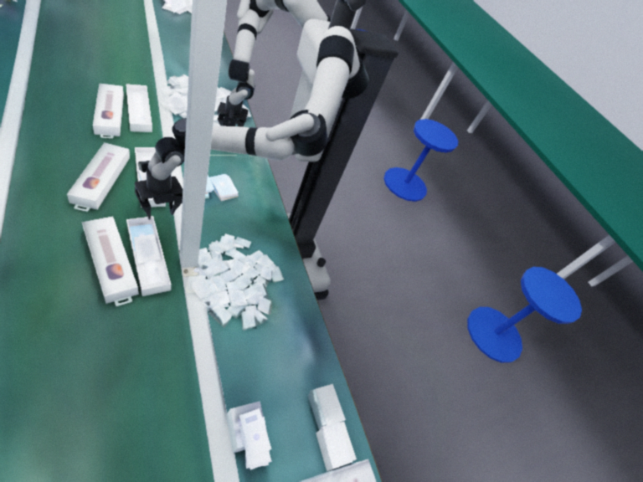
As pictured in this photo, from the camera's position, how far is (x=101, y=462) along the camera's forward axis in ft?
2.461

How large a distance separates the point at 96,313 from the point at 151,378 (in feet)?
0.697

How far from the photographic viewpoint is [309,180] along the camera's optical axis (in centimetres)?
155.8

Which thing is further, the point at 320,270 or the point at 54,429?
the point at 320,270

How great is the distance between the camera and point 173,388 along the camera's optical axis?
0.868 meters

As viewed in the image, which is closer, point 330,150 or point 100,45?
point 330,150

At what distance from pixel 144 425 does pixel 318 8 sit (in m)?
1.194

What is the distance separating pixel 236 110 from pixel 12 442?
107.9 cm

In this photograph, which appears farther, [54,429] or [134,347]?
[134,347]

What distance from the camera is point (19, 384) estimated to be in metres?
0.789

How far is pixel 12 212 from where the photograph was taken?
1015 mm

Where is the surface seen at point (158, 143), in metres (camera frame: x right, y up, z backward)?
(-0.382, 0.229, -0.908)

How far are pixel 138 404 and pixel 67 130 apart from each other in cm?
92.5

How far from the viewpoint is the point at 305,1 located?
3.685 feet

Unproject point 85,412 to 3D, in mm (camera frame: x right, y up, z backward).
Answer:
(-482, -352, -792)

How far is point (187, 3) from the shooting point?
1959 millimetres

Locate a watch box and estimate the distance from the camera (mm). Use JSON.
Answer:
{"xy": [83, 187], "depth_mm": 1082}

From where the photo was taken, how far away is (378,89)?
49.10 inches
